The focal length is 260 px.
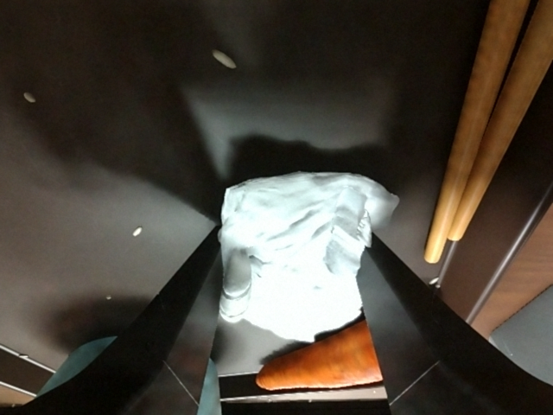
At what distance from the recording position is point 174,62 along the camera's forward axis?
0.223 feet

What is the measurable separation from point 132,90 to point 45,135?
33 mm

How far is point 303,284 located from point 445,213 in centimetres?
6.0

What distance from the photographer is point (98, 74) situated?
0.069 m

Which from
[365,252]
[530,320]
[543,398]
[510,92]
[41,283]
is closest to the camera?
[543,398]

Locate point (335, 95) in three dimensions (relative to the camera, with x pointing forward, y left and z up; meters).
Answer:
(0.074, -0.017, 0.032)

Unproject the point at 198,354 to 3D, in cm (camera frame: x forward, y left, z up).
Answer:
(7.6, 2.2, -4.2)

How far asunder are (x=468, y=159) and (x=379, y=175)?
0.026 meters

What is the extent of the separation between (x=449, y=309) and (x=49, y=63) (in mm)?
119

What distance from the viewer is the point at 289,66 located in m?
0.069

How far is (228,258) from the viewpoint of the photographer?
8.8cm

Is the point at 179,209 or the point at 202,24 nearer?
the point at 202,24

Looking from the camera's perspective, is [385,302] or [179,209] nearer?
[385,302]

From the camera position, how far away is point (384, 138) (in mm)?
83

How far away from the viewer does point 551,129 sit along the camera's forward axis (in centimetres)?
7.2

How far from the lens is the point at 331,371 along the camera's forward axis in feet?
0.506

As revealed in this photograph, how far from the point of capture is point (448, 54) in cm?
6.8
